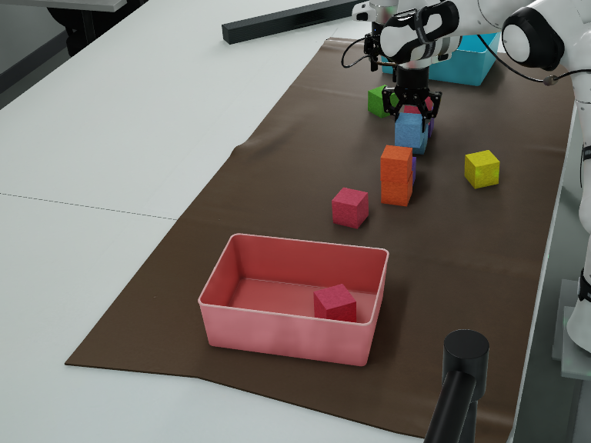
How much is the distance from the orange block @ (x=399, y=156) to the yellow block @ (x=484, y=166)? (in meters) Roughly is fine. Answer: 0.2
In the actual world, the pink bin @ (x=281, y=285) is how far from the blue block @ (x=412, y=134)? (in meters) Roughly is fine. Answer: 0.5
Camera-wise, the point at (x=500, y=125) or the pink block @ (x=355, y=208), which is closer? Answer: pink block @ (x=355, y=208)
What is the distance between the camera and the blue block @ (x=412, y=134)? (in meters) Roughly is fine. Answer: 2.1
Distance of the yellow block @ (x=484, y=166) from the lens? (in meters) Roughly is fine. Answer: 2.0
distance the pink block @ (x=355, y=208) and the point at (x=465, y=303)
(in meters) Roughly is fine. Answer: 0.3
